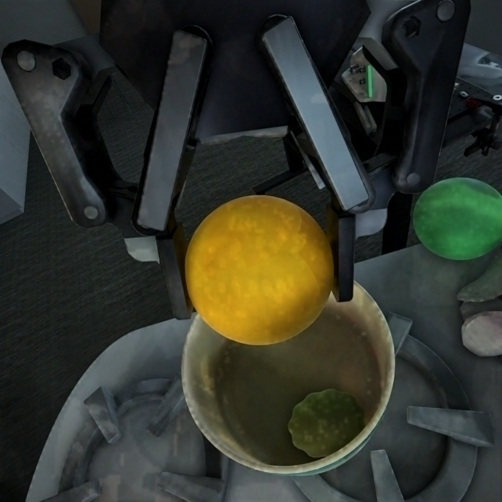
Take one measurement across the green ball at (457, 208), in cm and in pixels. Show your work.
Real size ~ 6.5 cm
Edge pixels: (457, 177), (457, 260)
Size in pixels = 260 - 177 = 83 px
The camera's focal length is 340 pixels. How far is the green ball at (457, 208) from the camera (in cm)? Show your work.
Depth = focal length * real size / size in pixels = 340 * 6.5 / 83 = 26.6 cm
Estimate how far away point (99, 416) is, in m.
0.262
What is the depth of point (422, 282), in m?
0.286
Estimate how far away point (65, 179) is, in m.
0.113
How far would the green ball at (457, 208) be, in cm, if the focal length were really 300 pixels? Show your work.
Depth = focal length * real size / size in pixels = 300 * 6.5 / 83 = 23.5 cm
